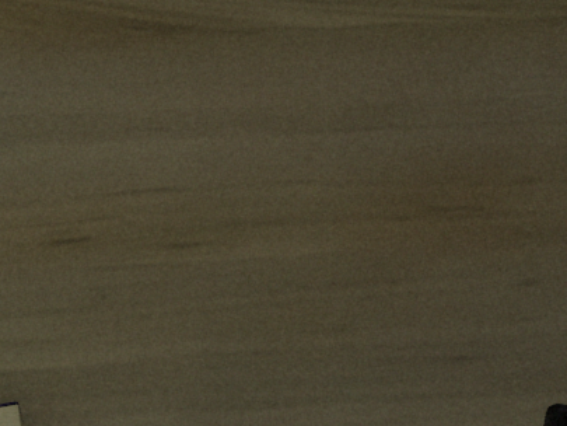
What's the length of the vector from the spot at (65,171) to the spot at (24,223) in cm? A rough figure will do. Say it as you would aloud. -> two centimetres
Tell which is farther away: the spot at (193,315) or the spot at (377,87). -> the spot at (377,87)
Compute the depth of the spot at (65,171) in camera coordinates. Use cm. A rough figure will do. Say it as you would aloud. -> thirty-three centimetres
What is the depth value of the spot at (226,374) in cm? A rough figure will do. Say it as you would aloud. -> twenty-nine centimetres
